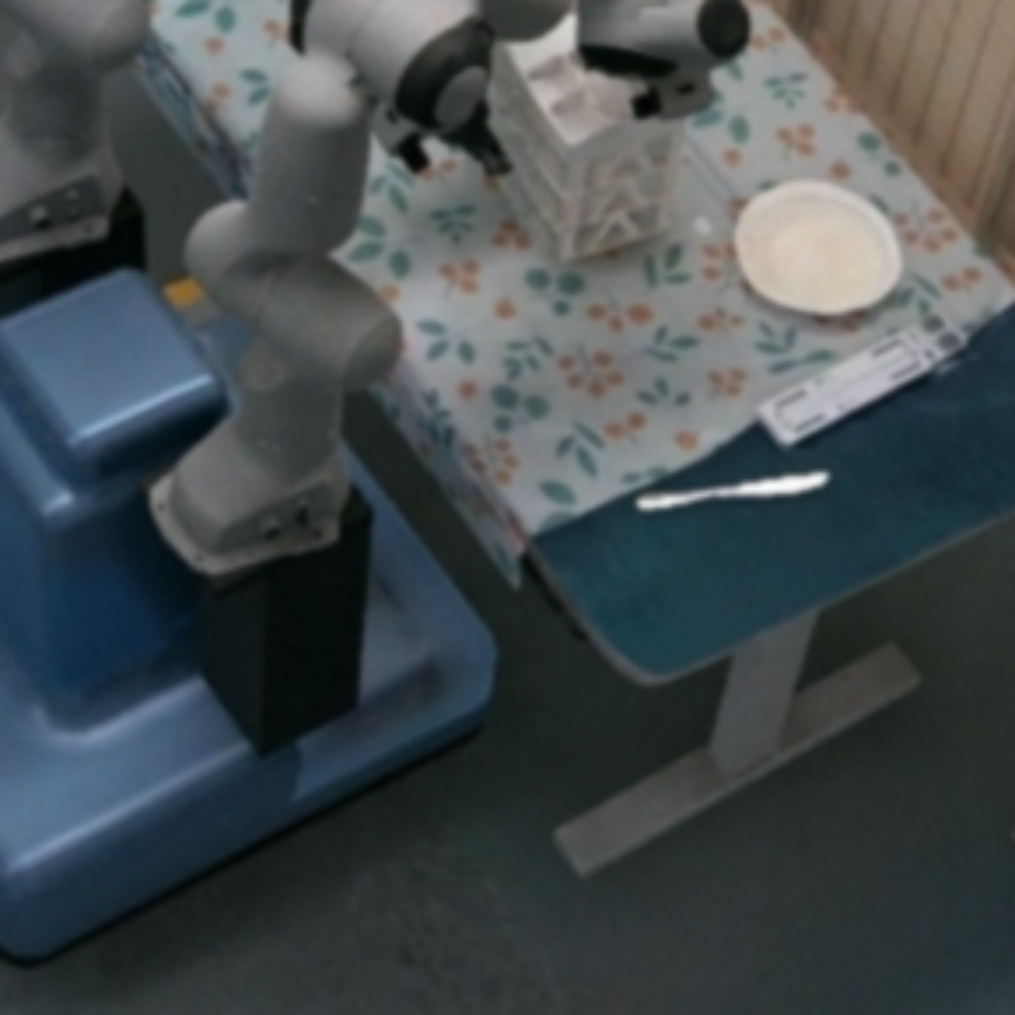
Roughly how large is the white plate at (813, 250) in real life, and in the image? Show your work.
Real size ≈ 20.1 cm
Edge pixels: (735, 248), (898, 248)
Apparent size = 898 − 735 = 163 px
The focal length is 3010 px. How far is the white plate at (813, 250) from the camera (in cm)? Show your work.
Depth = focal length × real size / apparent size = 3010 × 20.1 / 163 = 371.2 cm
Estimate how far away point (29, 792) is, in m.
3.613
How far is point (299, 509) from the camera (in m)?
3.266
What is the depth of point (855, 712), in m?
4.130
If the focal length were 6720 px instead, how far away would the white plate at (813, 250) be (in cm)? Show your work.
Depth = focal length × real size / apparent size = 6720 × 20.1 / 163 = 828.7 cm
